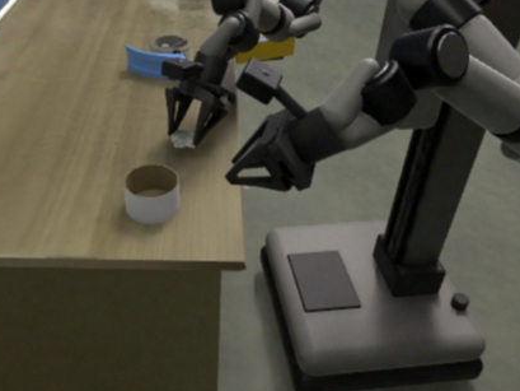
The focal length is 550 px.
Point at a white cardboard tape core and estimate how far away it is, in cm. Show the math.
Location: (167, 180)
Opposite edges: (124, 194), (179, 194)
Apparent size = 179 − 124 = 55 px
Actual size ≈ 7.8 cm
Depth = focal length × actual size ÷ apparent size = 550 × 7.8 ÷ 55 = 78.0 cm
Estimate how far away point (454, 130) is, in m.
1.156
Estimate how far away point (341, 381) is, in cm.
133.6
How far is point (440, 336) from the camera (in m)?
1.332
